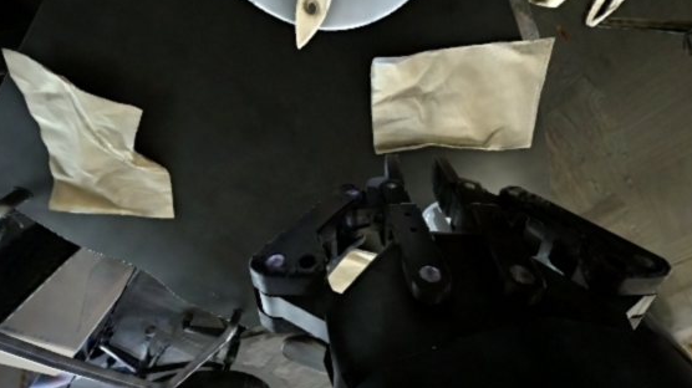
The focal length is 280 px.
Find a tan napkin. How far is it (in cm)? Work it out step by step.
Location: (441, 85)
Edge pixels: (371, 107), (540, 92)
Span in the image = sqrt((540 - 371)**2 + (107 - 92)**2) = 170 px
Physical span ~ 16.3 cm
Distance from the camera = focal length * physical span / span in the image = 280 * 16.3 / 170 = 26.8 cm
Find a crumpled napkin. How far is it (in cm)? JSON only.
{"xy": [130, 184], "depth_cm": 28.7}
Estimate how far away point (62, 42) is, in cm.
21.9
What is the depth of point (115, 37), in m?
0.220
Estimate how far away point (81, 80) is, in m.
0.235
